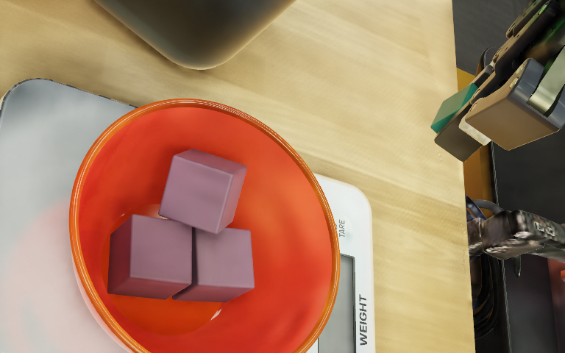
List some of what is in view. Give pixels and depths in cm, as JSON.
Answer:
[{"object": "purple block", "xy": [193, 184], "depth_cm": 29.1}, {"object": "green block", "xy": [455, 104], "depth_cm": 41.8}]

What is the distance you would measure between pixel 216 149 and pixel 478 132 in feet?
0.483

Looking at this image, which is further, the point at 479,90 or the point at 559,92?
the point at 479,90

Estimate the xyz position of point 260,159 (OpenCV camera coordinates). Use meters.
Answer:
(-0.009, -0.007, 0.319)

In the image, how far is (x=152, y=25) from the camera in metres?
0.367

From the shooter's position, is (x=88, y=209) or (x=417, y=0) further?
(x=417, y=0)

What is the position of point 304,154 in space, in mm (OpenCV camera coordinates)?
(12, -13, 420)

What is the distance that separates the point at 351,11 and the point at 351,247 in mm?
178

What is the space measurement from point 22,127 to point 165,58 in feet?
0.349

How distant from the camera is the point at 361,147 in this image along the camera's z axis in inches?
17.58

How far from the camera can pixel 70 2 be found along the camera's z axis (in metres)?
0.376

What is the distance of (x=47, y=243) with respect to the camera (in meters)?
0.295

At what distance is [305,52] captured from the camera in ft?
1.483

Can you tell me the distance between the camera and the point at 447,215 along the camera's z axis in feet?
1.521

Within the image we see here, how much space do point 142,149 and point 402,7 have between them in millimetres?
280

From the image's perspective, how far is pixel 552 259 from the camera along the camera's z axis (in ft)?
1.620

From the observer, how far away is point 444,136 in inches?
16.33

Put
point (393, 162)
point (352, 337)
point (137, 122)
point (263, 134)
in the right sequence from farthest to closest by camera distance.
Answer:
point (393, 162) → point (352, 337) → point (263, 134) → point (137, 122)
